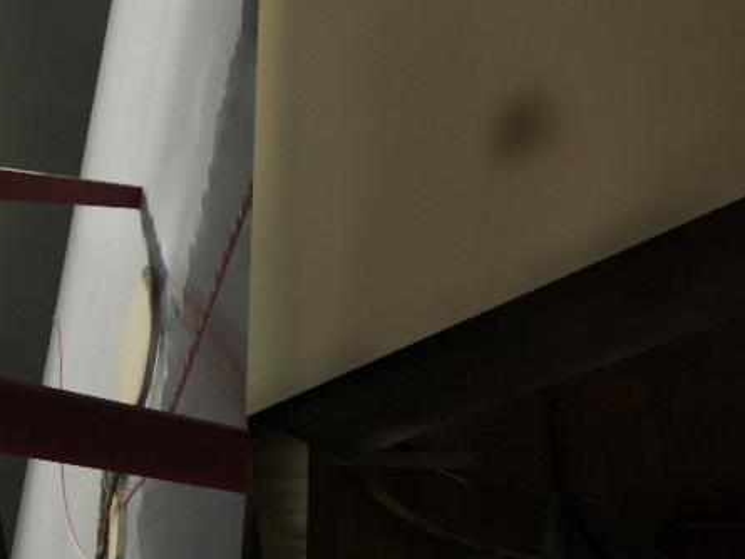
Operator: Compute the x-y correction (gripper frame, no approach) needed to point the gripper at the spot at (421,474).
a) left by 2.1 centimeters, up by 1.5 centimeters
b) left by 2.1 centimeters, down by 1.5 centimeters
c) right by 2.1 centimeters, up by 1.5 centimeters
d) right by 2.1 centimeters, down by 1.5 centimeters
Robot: d
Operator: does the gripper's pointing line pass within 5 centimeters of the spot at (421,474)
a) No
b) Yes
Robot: b
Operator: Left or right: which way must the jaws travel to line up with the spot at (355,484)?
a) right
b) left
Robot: a
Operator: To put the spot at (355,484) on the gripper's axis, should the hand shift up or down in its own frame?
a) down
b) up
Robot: a
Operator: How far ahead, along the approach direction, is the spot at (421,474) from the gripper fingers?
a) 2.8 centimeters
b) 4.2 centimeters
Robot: a
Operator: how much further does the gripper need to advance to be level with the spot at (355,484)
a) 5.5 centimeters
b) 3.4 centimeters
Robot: b
